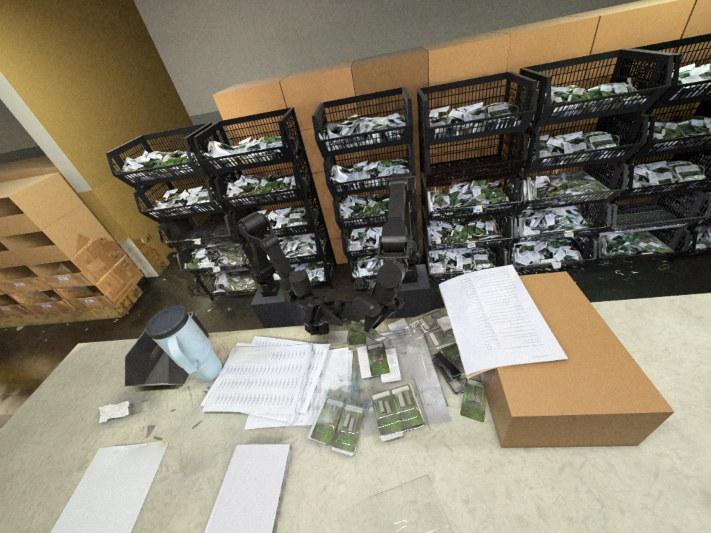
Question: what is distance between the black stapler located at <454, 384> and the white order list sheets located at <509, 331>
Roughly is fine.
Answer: 21 centimetres

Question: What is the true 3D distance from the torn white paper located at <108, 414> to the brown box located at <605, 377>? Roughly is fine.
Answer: 130 centimetres

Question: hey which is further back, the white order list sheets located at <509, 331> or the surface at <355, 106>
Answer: The surface at <355, 106>

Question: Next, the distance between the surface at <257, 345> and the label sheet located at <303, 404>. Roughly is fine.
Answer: 29 centimetres

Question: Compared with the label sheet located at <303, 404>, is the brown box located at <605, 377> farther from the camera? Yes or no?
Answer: No

